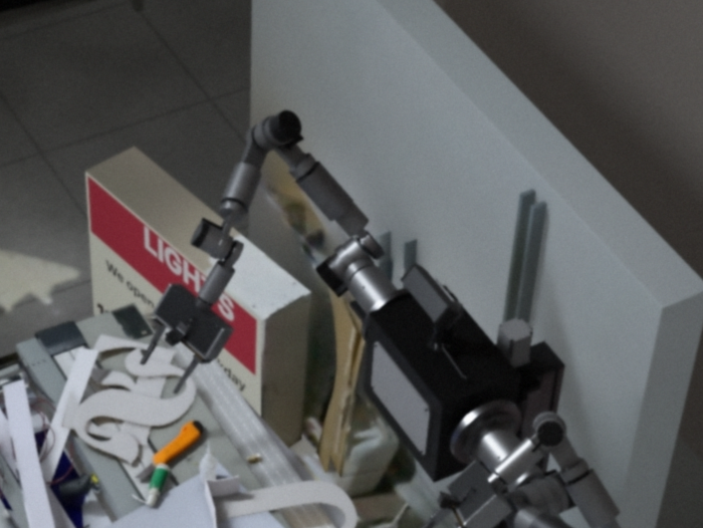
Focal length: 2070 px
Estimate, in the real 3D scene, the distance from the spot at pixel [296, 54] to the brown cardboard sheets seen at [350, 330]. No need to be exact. 0.8 metres
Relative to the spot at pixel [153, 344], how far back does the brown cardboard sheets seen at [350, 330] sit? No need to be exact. 1.0 metres
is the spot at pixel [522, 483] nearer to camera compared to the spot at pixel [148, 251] yes
